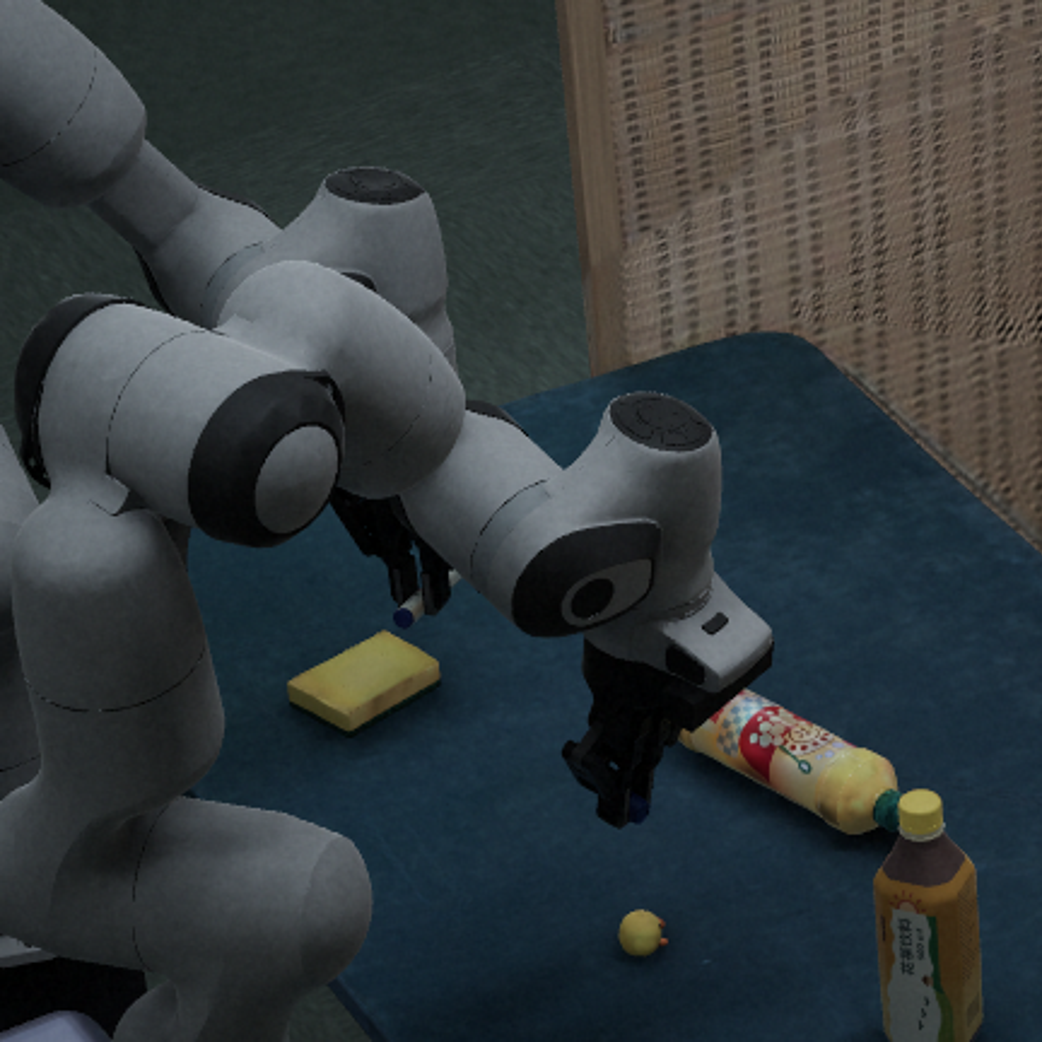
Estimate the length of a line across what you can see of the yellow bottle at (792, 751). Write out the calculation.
True size ≈ 5.6 cm
Endpoints: (773, 790), (808, 721)
Size in pixels = √((808 - 773)² + (790 - 721)²) = 77 px
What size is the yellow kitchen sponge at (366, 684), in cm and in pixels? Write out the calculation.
True size ≈ 10.2 cm
Endpoints: (307, 716), (425, 653)
Size in pixels = √((425 - 307)² + (716 - 653)²) = 134 px
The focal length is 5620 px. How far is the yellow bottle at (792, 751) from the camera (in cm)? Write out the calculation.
Depth = focal length × true size / size in pixels = 5620 × 5.6 / 77 = 408.7 cm
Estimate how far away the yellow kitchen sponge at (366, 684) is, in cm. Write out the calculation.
Depth = focal length × true size / size in pixels = 5620 × 10.2 / 134 = 427.8 cm
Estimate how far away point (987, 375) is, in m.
4.850
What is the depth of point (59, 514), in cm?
328.7
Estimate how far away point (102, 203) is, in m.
3.921
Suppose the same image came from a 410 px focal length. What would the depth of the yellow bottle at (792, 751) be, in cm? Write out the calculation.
Depth = focal length × true size / size in pixels = 410 × 5.6 / 77 = 29.8 cm
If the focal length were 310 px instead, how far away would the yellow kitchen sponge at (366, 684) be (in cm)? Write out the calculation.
Depth = focal length × true size / size in pixels = 310 × 10.2 / 134 = 23.6 cm
